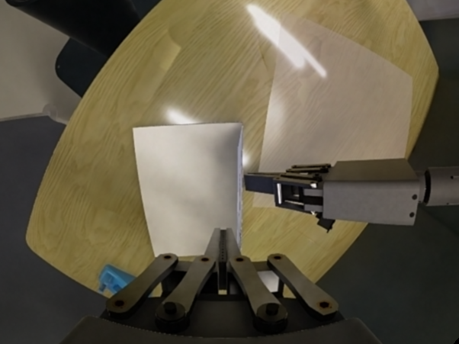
For a student exercise: find the displacement, in the gripper frame, from the fingertips to the surface at (144,191). Give it in cm. -> left 11.1, up 1.8, forward 11.4
How far off are the gripper fingertips from the white paperback book @ (175,167) (cm)? Leave out the unit. -> 14.0
Looking at the image, how far left or right of the fingertips is the surface at (277,195) (cm)? -> right 6.0
How far away from the viewer does the surface at (277,195) sit (cm)? Leave out the unit. -> 22.3
